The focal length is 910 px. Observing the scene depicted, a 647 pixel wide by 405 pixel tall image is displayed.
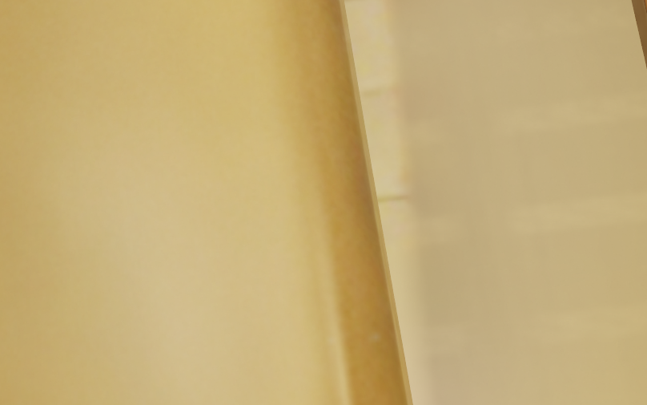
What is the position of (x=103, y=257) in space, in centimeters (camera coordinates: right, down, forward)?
(-17.1, 4.2, 70.6)

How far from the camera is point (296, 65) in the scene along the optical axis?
73.8 centimetres

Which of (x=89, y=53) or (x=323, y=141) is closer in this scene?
(x=323, y=141)

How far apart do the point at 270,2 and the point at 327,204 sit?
0.624 feet

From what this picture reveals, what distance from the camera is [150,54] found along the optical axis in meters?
0.76

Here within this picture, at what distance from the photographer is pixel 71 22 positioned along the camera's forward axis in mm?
788

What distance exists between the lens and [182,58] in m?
0.76

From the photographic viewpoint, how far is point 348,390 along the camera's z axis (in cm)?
64.1

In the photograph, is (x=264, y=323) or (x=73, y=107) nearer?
(x=264, y=323)

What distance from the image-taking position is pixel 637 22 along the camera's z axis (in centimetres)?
35.5

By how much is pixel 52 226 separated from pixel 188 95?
0.496 ft

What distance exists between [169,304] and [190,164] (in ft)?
0.38

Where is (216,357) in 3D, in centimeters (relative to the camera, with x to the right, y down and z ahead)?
(-7.8, 11.3, 66.3)

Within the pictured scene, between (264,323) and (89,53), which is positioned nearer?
(264,323)

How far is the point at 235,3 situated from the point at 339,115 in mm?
137

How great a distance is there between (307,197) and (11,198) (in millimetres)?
243

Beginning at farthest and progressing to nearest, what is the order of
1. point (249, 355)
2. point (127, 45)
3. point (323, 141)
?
point (127, 45) → point (323, 141) → point (249, 355)

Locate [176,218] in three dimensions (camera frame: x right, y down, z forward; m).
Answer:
(-0.114, 0.012, 0.707)

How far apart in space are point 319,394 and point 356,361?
0.116 ft

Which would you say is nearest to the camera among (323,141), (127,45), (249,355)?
(249,355)

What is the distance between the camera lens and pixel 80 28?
785 mm

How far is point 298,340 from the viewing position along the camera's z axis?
2.158 feet

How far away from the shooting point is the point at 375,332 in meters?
0.66
